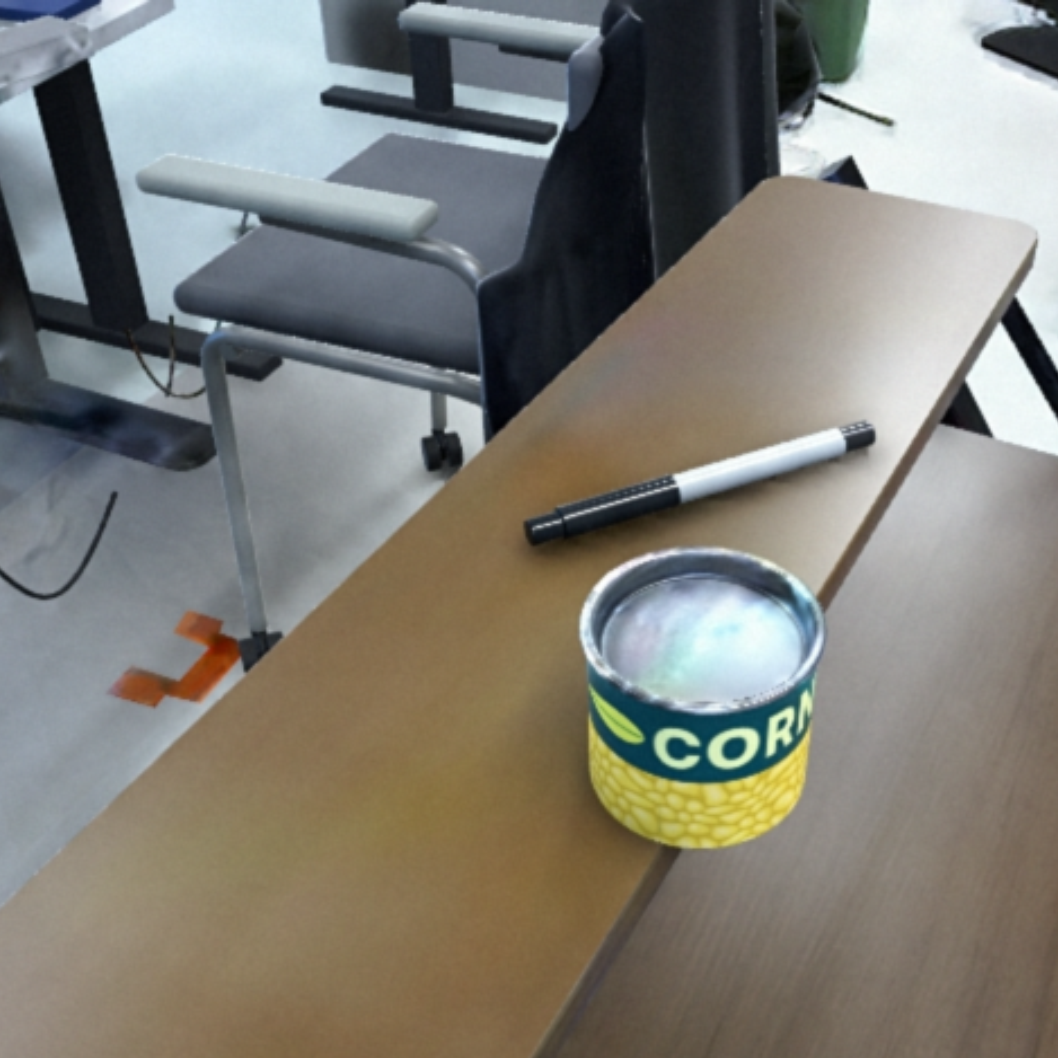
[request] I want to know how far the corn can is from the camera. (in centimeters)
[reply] 36.5 centimetres
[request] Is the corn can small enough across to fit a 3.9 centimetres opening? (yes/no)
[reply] No
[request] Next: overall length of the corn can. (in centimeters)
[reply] 8.4 centimetres
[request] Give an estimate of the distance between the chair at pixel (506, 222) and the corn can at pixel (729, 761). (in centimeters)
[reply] 121.7 centimetres
